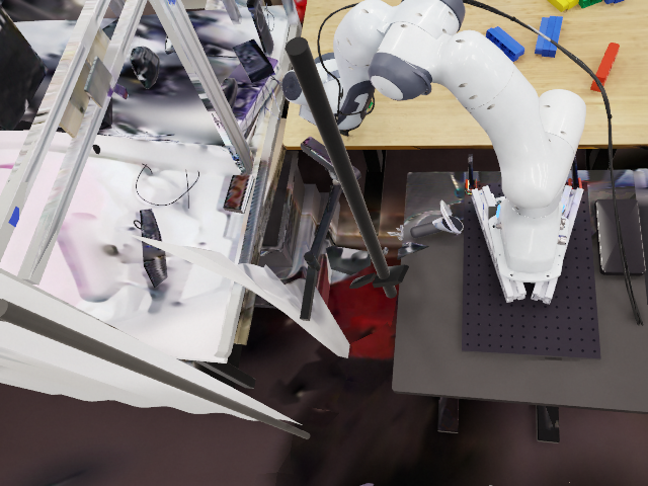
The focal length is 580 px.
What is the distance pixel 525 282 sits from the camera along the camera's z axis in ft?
4.629

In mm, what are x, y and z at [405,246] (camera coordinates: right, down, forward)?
(214, 9, 1525)

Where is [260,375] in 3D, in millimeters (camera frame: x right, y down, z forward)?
(-251, 525, 2306)

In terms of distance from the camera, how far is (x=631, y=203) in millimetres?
1428

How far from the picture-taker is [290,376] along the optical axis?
2.280 m

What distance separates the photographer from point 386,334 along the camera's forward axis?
89.27 inches

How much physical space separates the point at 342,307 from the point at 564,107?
55.38 inches

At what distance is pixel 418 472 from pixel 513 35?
1.485 metres

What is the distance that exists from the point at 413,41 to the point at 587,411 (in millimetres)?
1577

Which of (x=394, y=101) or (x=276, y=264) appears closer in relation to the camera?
(x=394, y=101)

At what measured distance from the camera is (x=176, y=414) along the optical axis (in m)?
2.313

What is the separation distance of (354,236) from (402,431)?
81.1 centimetres

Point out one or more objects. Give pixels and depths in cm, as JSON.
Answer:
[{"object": "red building block", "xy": [609, 64], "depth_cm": 158.2}]

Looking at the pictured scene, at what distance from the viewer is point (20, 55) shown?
2138 mm

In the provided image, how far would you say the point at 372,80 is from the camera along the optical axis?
104.6 cm

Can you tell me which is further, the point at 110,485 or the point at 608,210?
the point at 110,485

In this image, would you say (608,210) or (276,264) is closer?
(608,210)

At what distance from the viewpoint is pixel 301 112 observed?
5.242ft
